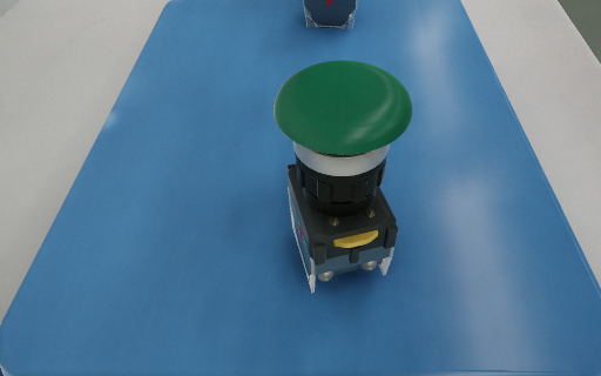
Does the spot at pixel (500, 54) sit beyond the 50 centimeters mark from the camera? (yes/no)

No

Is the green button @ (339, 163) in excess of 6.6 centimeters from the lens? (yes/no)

Yes

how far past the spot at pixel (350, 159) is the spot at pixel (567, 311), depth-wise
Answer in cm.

3.7 centimeters

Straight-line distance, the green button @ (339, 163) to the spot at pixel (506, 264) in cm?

9.4 centimeters

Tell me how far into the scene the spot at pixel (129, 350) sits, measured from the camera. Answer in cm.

15.4 centimeters

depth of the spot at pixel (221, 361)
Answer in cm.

15.0 centimeters

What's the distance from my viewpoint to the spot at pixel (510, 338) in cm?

15.1 centimeters

